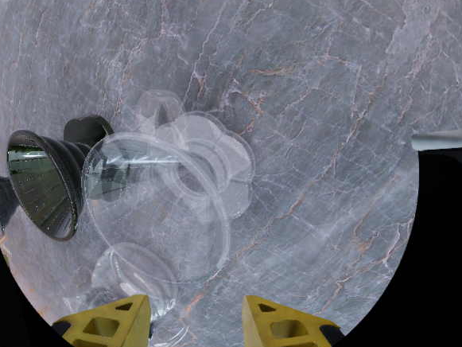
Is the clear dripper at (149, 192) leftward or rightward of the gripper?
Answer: left
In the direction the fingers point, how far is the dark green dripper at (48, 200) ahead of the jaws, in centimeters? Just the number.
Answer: 13.8
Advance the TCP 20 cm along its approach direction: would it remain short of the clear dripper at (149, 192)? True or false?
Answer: false
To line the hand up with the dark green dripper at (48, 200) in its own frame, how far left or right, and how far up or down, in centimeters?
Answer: left: 15.3, down: 3.8
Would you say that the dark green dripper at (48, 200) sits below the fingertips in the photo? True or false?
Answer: false
